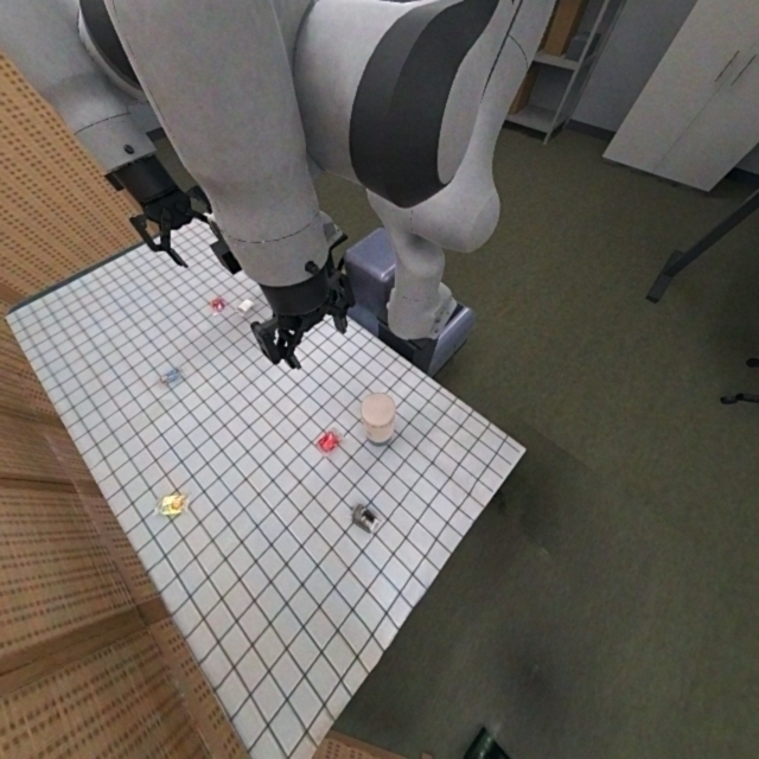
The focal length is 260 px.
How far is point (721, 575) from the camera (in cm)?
107.7
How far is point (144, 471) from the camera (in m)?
0.596
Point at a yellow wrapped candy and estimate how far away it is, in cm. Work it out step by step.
Pixel: (183, 504)
Edge pixels: (155, 506), (189, 502)
Size in pixels = sqrt((189 - 155)^2 + (506 - 502)^2) = 34 px
Real size: about 7.2 cm
Depth = focal length * real size / size in pixels = 260 * 7.2 / 34 = 55.1 cm
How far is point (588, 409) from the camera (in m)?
1.406
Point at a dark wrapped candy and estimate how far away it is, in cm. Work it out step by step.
Pixel: (372, 521)
Edge pixels: (349, 507), (377, 527)
Size in pixels = sqrt((377 - 349)^2 + (527 - 507)^2) = 34 px
Real size: about 6.9 cm
Depth = focal length * real size / size in pixels = 260 * 6.9 / 34 = 52.8 cm
